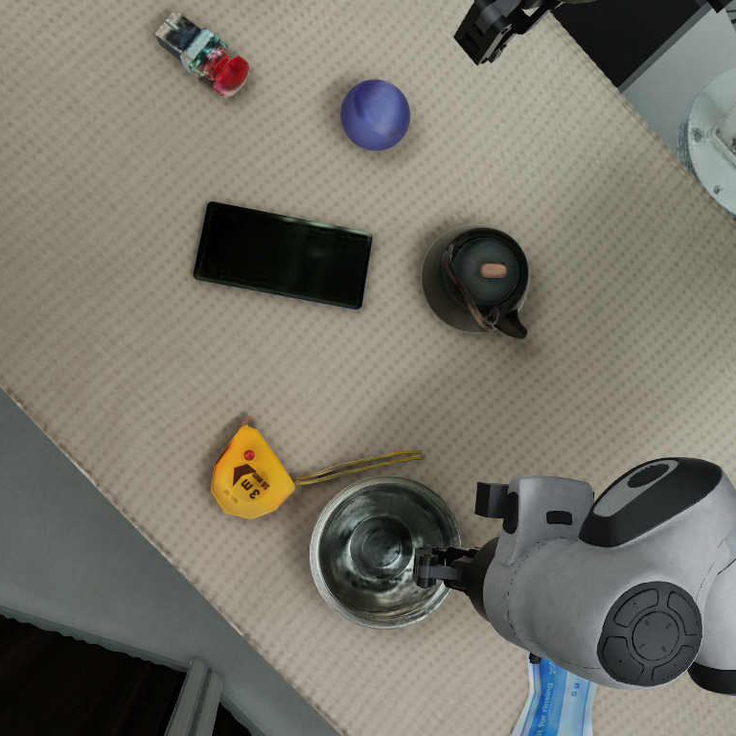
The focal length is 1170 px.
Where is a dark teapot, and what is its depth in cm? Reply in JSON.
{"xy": [453, 305], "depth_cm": 106.1}
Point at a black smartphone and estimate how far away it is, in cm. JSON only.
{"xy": [307, 260], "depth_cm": 108.7}
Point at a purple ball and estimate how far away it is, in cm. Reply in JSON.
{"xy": [374, 111], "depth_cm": 104.8}
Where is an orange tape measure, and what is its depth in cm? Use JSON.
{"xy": [243, 464], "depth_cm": 104.8}
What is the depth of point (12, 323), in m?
1.048
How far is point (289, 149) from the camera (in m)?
1.097
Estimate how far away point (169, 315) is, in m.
1.071
